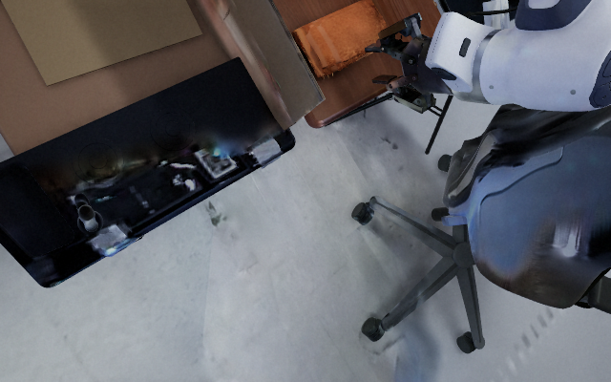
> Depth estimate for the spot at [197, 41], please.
Maybe 77.7 cm.
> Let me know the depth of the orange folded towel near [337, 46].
Estimated at 72.1 cm.
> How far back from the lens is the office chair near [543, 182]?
95.6 cm, roughly.
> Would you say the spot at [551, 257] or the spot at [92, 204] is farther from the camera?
Looks like the spot at [551, 257].
